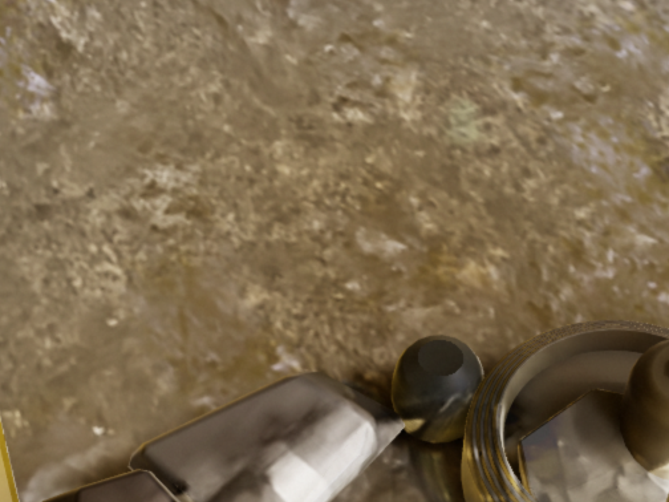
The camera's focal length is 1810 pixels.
Query: Out of the dark grey rounded knob located at (450, 385) and the spot at pixel (266, 81), which one is the farther away? Tell me briefly.
Result: The spot at pixel (266, 81) is the more distant one.
Query: At what distance from the camera does the spot at pixel (353, 320) appear? Tell me briefly.
Result: Around 1.35 metres.
Query: How much distance separates the camera from the spot at pixel (562, 389)? Tell me briefly.
Result: It's 1.25 metres away.
Query: what is distance of the spot at pixel (475, 385) to the camera
Tell me briefly.
Result: That's 1.25 metres.
Query: How far away from the viewer does the spot at pixel (544, 280) sit? Tell me briefly.
Result: About 1.38 metres.
Query: Distance of the dark grey rounded knob located at (450, 385) relative to the spot at pixel (562, 389)? Tell me briefly.
Result: approx 0.08 metres
Query: What distance is the spot at pixel (432, 438) from the camera at? Tell me briefly.
Result: That's 1.27 metres.
